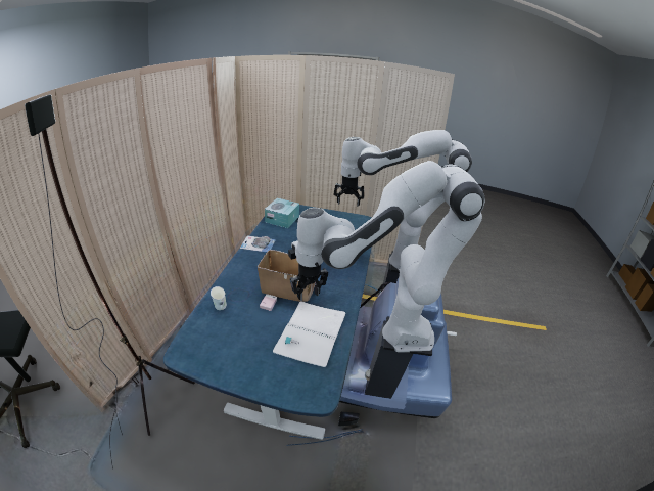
Question: How far are the office chair at <9, 338> and the white open spiral notebook at <318, 325> from each other?
Options: 200 cm | 91 cm
Answer: 200 cm

Question: Depth to the white open spiral notebook at <318, 325>, please.
Options: 243 cm | 123 cm | 31 cm | 62 cm
Answer: 123 cm

Question: how far away is the blister pack at <268, 243> from the camera in this shot
Options: 1257 cm | 640 cm | 166 cm | 326 cm
Answer: 166 cm

Question: If you measured from the camera, how much farther would the office chair at <9, 338> be than the black tripod stand at <36, 119>?
Options: 92 cm | 262 cm | 54 cm | 155 cm
Answer: 54 cm

Question: What's the distance from my viewpoint to the teal product box at <276, 213>?
Options: 387 cm | 180 cm | 835 cm | 1800 cm
Answer: 180 cm

Question: From the camera's point of view, how much farther is the surface at <379, 378> than the surface at <437, 167>?
Options: 111 cm | 489 cm | 233 cm | 53 cm
Answer: 53 cm

Question: From where this photo was taken, how far away is the surface at <240, 239>?
Options: 537 cm | 120 cm | 254 cm
Answer: 254 cm

Question: Report the depth value at the surface at <214, 275>.
Options: 217 cm | 358 cm
Answer: 217 cm

